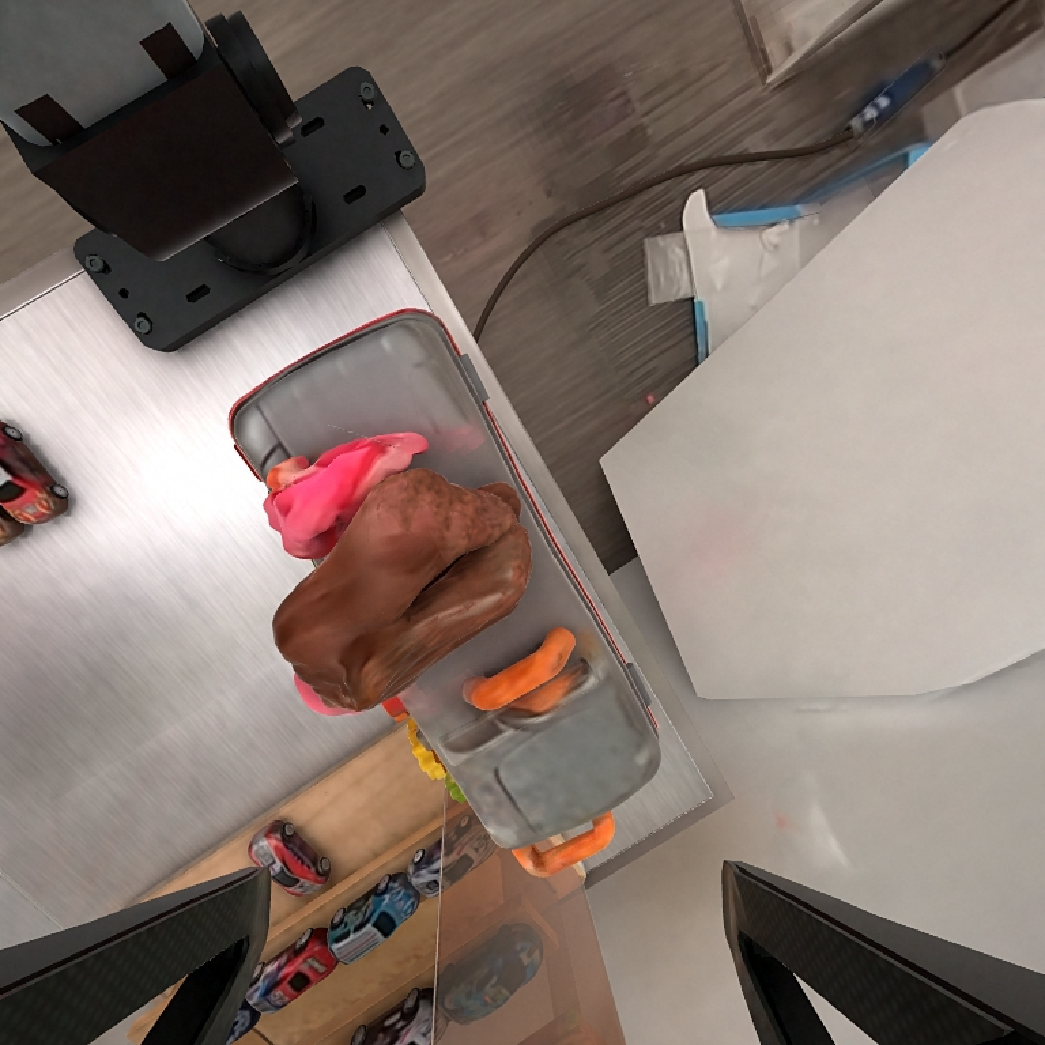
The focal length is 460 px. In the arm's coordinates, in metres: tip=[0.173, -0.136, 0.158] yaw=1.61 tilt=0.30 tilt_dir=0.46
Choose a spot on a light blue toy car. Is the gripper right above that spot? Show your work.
Light blue toy car: pixel (365, 932)
Where the gripper would land: (479, 641)
Error right in the image ≈ -0.075 m
Error up in the image ≈ -0.226 m
Image right, in the arm's axes = (cos(yaw), sin(yaw)) = (cos(1.61), sin(1.61)) = (-0.039, 0.999)
Image up, in the arm's axes = (-sin(yaw), cos(yaw)) = (-0.999, -0.039)
Move = error right × image right + error up × image up = -0.075 × (-0.039, 0.999) + (-0.226) × (-0.999, -0.039) = (0.229, -0.066) m
Goal = tip + move = (0.173, -0.136) + (0.229, -0.066) = (0.402, -0.202) m
Length of the move = √(0.229² + (-0.066)²) = 0.238 m
Lined up (within 0.02 m)? 0.238 ≥ 0.02, so no
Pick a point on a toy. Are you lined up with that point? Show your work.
Toy: pixel (399, 595)
Where the gripper would land: (479, 641)
Error right in the image ≈ -0.025 m
Error up in the image ≈ 0.045 m
Image right, in the arm's axes = (cos(yaw), sin(yaw)) = (cos(1.61), sin(1.61)) = (-0.039, 0.999)
Image up, in the arm's axes = (-sin(yaw), cos(yaw)) = (-0.999, -0.039)
Move = error right × image right + error up × image up = -0.025 × (-0.039, 0.999) + 0.045 × (-0.999, -0.039) = (-0.044, -0.027) m
Goal = tip + move = (0.173, -0.136) + (-0.044, -0.027) = (0.129, -0.163) m
Length of the move = √((-0.044)² + (-0.027)²) = 0.052 m
Lined up (within 0.02 m)? 0.052 ≥ 0.02, so no
